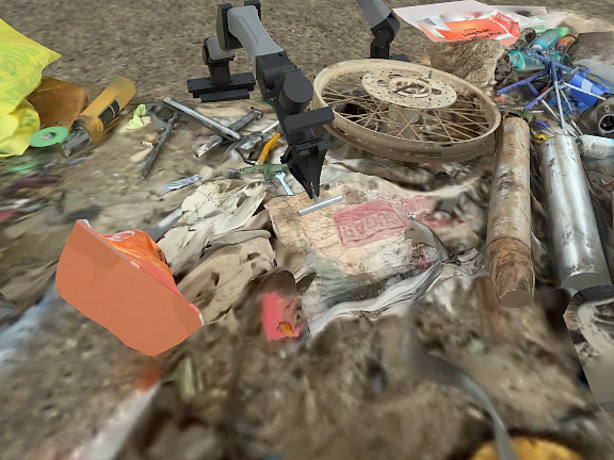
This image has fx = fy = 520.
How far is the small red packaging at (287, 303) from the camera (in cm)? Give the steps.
Real size ~ 6.9 cm
Endpoints: (265, 308), (301, 301)
Size in the image = sqrt((301 - 265)**2 + (308 - 301)**2) = 37 px
Distance = focal length * real size / size in the image = 520 * 6.9 / 37 = 97.0 cm
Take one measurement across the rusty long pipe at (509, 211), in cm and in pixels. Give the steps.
Real size ~ 8.6 cm
Endpoints: (488, 213), (530, 211)
Size in the image = sqrt((530 - 488)**2 + (213 - 211)**2) = 42 px
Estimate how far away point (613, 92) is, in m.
1.546
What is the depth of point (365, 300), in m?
1.013
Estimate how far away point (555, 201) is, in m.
1.143
